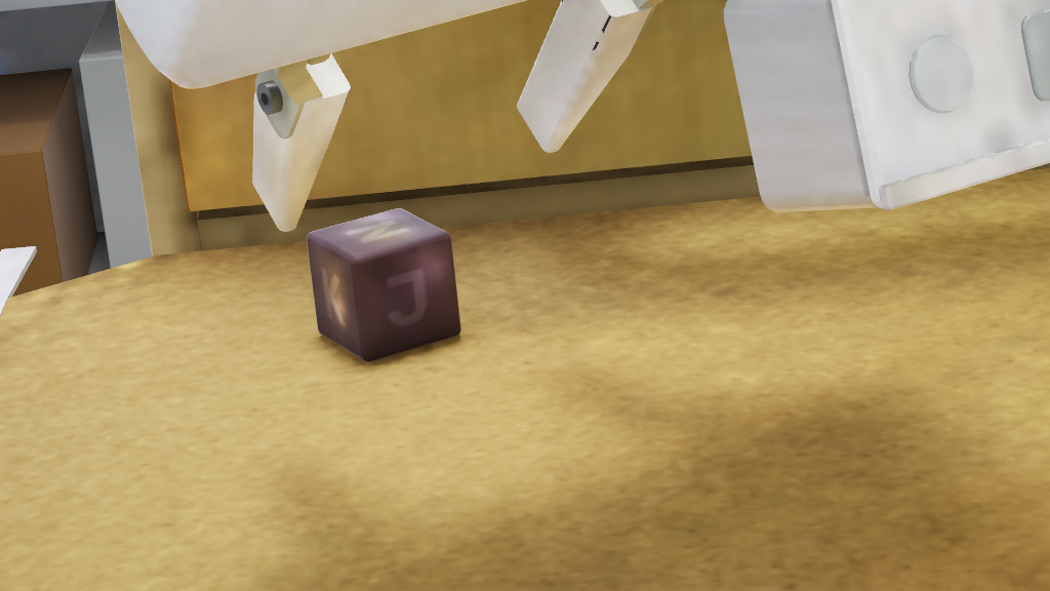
### Test: the purple block width greater than 0.097 m? (Y/N)
N

